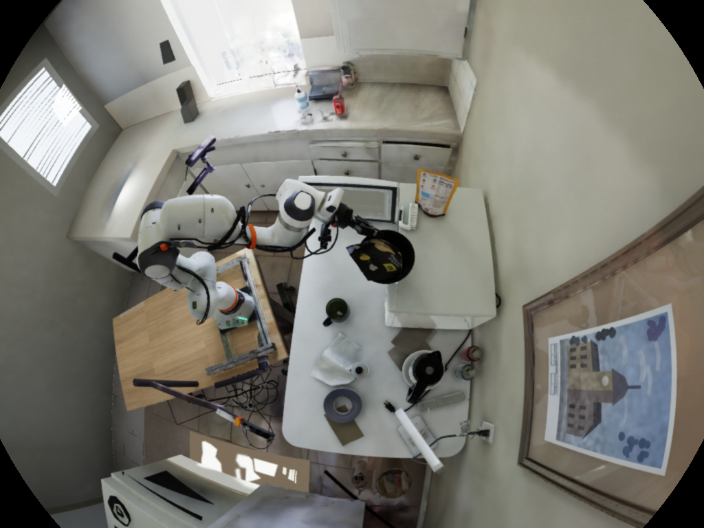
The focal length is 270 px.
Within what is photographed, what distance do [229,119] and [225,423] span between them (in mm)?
2222

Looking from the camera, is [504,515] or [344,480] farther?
[344,480]

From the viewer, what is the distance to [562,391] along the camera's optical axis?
0.418 metres

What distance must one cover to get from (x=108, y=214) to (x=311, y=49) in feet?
5.884

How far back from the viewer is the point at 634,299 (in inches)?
10.38

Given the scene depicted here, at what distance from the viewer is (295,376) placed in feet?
3.592

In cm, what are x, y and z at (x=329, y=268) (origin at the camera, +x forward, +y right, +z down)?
(127.2, -10.5, 2.1)

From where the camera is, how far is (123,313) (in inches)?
50.19

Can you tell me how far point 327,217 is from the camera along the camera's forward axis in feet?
2.604

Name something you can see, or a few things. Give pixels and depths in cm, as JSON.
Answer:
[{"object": "food pouch", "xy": [437, 191], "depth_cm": 87.6}, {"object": "black snack bag", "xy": [368, 254], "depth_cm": 81.4}, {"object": "electric kettle", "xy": [427, 369], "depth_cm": 85.3}, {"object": "white paper towel", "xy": [333, 360], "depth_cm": 106.4}]

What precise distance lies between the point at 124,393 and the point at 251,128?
1.808m

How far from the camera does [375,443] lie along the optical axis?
957 millimetres

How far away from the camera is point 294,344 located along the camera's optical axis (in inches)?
45.24

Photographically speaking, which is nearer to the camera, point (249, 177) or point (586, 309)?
point (586, 309)

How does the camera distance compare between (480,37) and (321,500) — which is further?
(321,500)

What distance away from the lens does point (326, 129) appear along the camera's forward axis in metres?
1.368

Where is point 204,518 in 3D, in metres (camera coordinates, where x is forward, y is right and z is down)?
(0.833, -0.794, 1.371)

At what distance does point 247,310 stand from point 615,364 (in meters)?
1.245
